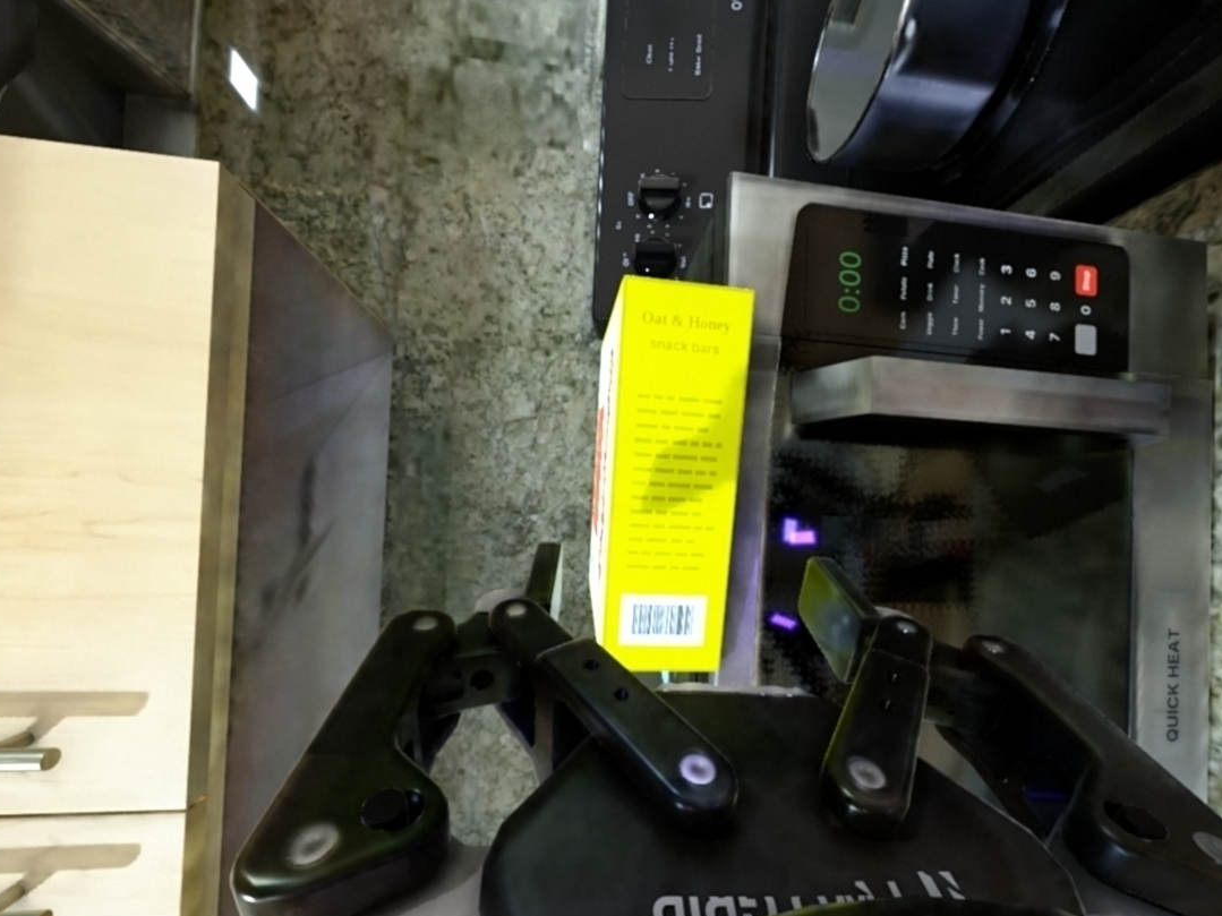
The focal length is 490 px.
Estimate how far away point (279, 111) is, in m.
0.59
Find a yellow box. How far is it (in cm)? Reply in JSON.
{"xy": [658, 625], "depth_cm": 20.1}
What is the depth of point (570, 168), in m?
0.63
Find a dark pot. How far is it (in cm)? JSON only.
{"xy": [938, 62], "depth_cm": 33.0}
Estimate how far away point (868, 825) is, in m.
0.07
